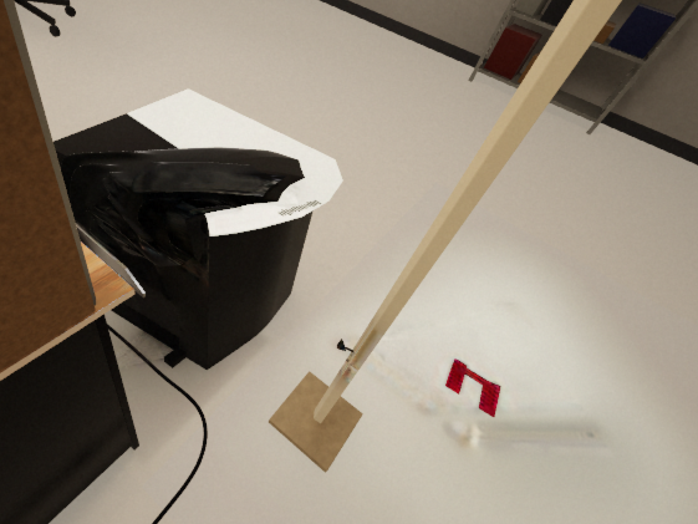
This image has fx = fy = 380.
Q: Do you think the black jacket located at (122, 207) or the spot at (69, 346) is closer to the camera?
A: The spot at (69, 346).
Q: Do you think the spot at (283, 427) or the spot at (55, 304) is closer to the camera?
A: The spot at (55, 304).
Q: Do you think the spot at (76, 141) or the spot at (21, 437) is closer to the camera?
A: The spot at (21, 437).
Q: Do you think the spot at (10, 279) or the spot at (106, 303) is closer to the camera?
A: The spot at (10, 279).
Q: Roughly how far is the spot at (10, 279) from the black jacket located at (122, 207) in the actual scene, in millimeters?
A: 371 mm.
